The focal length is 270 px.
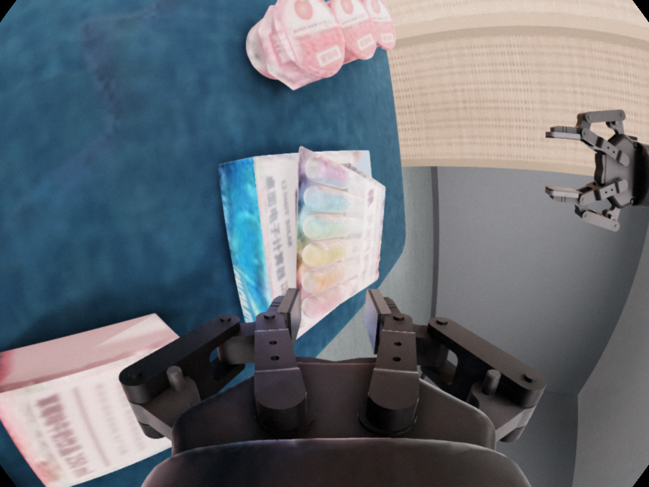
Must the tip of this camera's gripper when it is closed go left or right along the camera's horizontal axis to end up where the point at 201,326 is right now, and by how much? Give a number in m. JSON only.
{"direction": "left", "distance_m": 0.055}

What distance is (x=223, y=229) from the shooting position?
0.555 ft

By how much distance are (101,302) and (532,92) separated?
98.8cm

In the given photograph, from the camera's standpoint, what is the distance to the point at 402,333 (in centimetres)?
8.7

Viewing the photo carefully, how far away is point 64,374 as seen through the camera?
6.3 centimetres

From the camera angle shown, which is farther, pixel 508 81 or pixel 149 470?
pixel 508 81

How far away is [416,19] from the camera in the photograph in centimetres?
61.9

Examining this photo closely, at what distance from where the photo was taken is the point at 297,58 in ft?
0.46

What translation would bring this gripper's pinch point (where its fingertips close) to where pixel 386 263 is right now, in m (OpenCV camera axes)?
(0.086, -0.008, 0.236)

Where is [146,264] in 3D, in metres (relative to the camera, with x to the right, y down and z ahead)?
(-0.099, 0.012, 0.128)

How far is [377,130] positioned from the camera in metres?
0.33

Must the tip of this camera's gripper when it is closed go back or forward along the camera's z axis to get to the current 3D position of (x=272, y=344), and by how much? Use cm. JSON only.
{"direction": "back", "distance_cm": 6.8}

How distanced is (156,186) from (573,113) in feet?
3.22

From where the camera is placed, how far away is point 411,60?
0.72 metres

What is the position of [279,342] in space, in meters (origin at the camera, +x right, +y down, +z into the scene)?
(-0.015, 0.032, 0.082)

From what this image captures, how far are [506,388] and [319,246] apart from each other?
0.361ft

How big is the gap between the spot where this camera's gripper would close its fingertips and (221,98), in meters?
0.15

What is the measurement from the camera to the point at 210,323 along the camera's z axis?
0.332 feet

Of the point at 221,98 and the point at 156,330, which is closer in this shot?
the point at 156,330

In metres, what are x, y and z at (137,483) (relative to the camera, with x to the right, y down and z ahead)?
(-0.137, 0.176, 0.106)

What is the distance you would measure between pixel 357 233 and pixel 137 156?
0.15 m

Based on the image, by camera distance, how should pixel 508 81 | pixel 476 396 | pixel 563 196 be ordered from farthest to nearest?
1. pixel 508 81
2. pixel 563 196
3. pixel 476 396

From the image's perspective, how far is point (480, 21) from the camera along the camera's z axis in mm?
516

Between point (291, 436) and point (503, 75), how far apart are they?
93.8 cm

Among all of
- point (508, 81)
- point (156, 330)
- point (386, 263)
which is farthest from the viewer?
point (508, 81)

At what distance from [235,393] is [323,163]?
11.2 cm
